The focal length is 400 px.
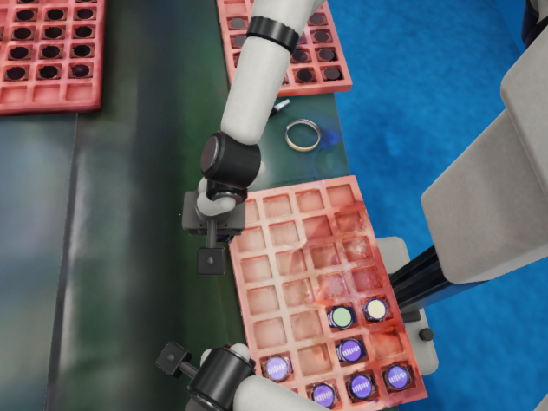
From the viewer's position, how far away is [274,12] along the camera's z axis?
0.46 metres

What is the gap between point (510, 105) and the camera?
434 millimetres

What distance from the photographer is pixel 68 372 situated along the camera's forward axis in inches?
27.73

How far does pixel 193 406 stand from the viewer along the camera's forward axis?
60.3cm

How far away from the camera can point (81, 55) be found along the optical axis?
0.95m

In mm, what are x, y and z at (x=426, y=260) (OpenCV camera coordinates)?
(366, 133, 965)

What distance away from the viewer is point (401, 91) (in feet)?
6.52

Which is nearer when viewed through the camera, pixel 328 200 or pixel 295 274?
pixel 295 274

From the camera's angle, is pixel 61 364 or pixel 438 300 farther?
pixel 438 300

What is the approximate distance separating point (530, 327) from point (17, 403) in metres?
1.68

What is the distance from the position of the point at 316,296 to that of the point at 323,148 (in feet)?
1.15

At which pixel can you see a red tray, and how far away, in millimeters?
[11, 94], 902 millimeters

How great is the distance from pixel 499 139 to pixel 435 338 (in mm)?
1212

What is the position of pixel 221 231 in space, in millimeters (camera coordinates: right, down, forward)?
(-87, 44, 666)

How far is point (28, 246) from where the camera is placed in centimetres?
78.0

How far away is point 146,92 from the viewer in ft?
3.16

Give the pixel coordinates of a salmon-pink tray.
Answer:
(332,258)

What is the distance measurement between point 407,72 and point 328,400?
70.33 inches
